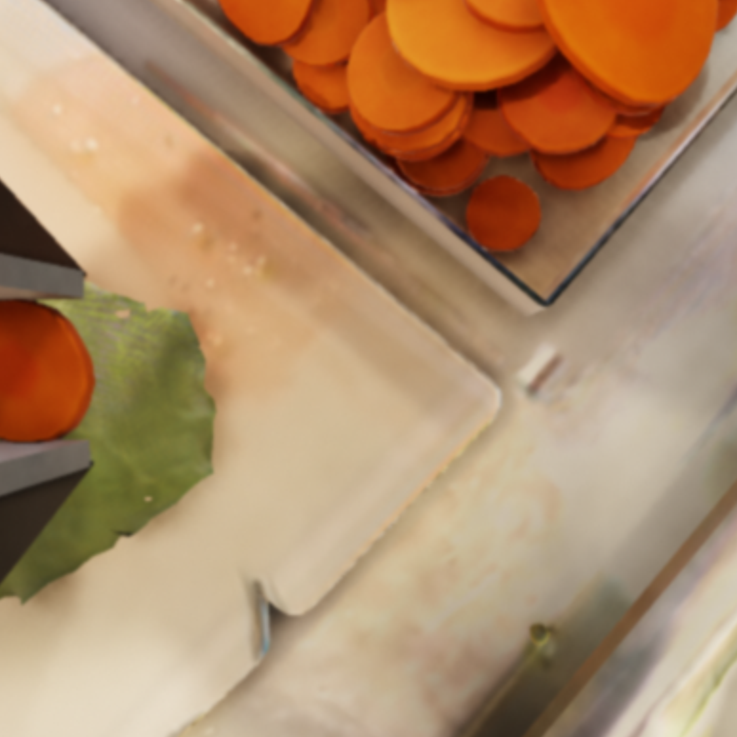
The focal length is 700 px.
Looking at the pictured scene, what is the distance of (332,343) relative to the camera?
203 millimetres

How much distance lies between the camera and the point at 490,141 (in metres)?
0.187

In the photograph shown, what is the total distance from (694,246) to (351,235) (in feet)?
0.323

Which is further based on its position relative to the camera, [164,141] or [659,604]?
[164,141]

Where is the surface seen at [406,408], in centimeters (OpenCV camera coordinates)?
(1.1, 1.1, 20.0)

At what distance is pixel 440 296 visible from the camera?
20.6 cm

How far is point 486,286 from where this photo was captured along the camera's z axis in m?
0.204

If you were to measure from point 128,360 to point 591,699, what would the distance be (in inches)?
5.94

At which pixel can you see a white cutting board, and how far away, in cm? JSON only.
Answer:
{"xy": [202, 585], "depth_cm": 21.0}

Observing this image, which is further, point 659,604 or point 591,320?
point 591,320

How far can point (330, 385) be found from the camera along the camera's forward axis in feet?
0.666

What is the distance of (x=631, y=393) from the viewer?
20.0 centimetres

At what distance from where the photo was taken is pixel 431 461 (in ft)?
0.655

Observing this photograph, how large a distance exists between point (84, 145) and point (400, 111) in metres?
0.097

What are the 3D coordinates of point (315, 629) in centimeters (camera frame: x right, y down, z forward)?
(-1.6, 7.9, 21.5)

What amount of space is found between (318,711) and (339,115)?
17.9cm

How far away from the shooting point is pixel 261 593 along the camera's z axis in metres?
0.208
